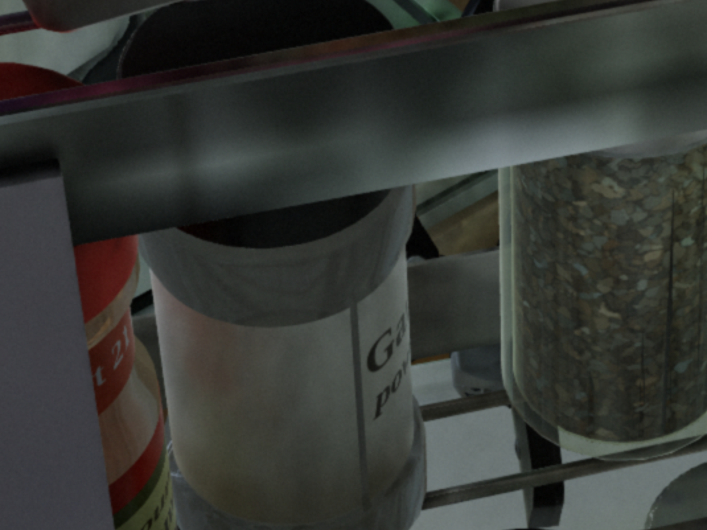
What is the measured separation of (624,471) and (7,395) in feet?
2.823

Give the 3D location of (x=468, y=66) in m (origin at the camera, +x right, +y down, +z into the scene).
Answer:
(0.015, -0.027, 0.415)

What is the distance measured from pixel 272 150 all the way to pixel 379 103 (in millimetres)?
16

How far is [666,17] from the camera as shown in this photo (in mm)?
418

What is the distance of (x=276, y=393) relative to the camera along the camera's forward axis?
1.629 feet

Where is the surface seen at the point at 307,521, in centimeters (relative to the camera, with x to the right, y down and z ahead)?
(-0.8, 4.3, 52.0)

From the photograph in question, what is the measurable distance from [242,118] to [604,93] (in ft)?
0.167

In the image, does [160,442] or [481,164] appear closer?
[481,164]

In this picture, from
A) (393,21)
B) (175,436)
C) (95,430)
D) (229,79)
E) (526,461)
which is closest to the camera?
(229,79)

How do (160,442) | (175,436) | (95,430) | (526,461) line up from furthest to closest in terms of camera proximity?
(526,461) → (175,436) → (160,442) → (95,430)

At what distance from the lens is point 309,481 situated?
0.513 metres

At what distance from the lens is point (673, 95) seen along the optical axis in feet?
1.404

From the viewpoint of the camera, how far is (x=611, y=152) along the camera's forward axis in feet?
1.612

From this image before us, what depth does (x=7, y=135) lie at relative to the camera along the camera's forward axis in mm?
405

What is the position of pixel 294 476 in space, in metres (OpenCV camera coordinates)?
(-0.010, 0.035, 0.511)

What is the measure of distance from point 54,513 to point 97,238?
53 mm

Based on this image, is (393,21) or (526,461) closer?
(526,461)

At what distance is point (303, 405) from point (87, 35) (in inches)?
33.93

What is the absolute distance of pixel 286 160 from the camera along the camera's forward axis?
0.420 meters

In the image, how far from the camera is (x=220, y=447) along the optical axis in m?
0.511

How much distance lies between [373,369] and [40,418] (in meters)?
0.079

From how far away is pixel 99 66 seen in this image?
1356 millimetres

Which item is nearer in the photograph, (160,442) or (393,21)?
(160,442)
